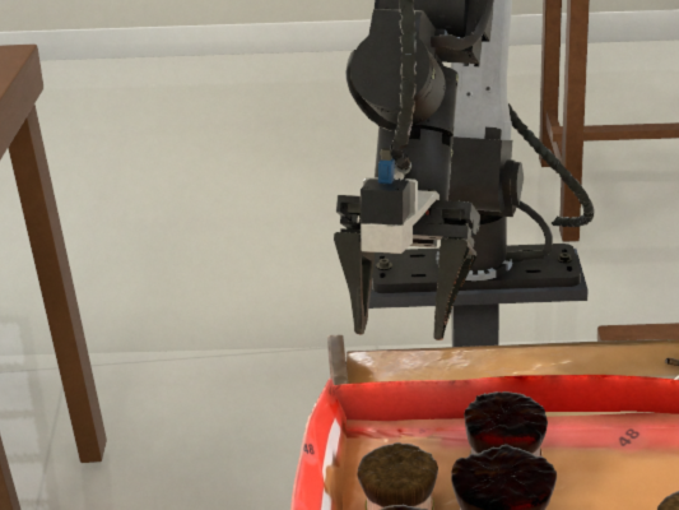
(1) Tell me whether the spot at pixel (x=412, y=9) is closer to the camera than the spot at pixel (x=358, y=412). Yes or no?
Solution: yes
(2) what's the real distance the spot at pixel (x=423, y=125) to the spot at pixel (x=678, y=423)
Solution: 29.0 cm
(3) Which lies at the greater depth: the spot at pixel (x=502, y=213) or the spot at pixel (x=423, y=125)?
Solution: the spot at pixel (x=502, y=213)
